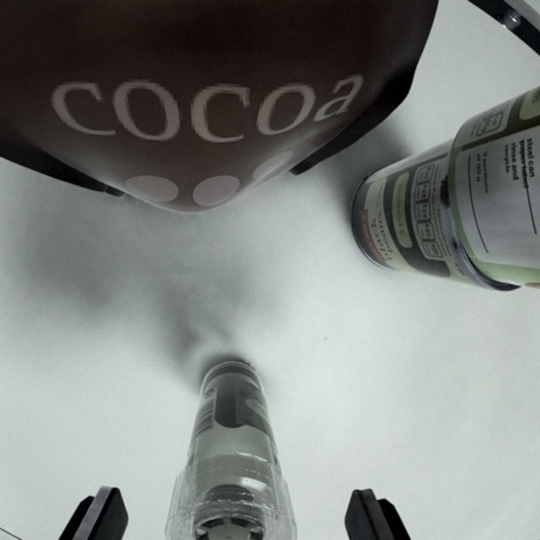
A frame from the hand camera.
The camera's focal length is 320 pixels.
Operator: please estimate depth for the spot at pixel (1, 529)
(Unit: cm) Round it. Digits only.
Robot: 23
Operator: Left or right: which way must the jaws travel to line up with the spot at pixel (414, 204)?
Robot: right
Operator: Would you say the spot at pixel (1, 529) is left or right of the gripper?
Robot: left
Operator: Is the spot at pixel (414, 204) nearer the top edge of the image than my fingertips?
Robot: yes
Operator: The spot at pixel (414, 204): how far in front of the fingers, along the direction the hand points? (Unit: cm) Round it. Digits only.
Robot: 3
